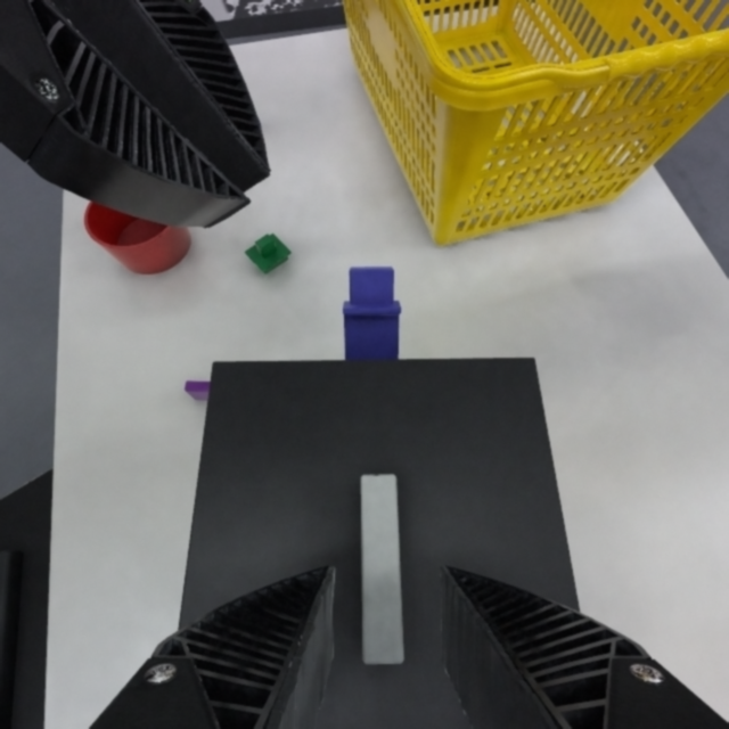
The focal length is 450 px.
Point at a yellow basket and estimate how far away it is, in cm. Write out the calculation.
Location: (398, 95)
Opposite edges: (380, 123), (695, 123)
Span in the image = 695 - 380 = 315 px
Real span ≈ 26.3 cm
Distance from the camera = focal length * real span / span in the image = 450 * 26.3 / 315 = 37.6 cm
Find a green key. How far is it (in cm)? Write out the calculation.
Location: (278, 253)
Opposite edges: (255, 265), (281, 242)
Span in the image = sqrt((281 - 255)^2 + (265 - 242)^2) = 35 px
Real span ≈ 3.3 cm
Distance from the camera = focal length * real span / span in the image = 450 * 3.3 / 35 = 42.4 cm
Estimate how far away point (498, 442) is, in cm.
17.4
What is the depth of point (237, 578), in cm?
15.5
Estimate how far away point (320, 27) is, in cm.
162.8
